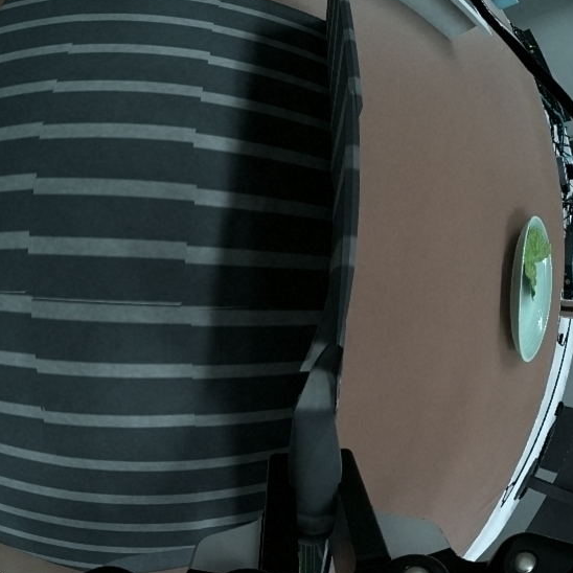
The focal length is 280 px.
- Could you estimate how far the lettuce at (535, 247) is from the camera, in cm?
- The distance between the lens and the lettuce at (535, 247) is 27.4 cm.
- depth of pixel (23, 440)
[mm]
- Pixel (23, 440) sits 82 mm from the camera.
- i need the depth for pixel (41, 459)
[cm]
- The depth of pixel (41, 459) is 8.5 cm.
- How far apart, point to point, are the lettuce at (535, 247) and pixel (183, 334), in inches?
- The distance from the lettuce at (535, 247) to pixel (183, 334) is 16.4 in.
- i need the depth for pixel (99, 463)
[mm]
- The distance between the lens and pixel (99, 463) is 100 mm.
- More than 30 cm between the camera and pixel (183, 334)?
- No.
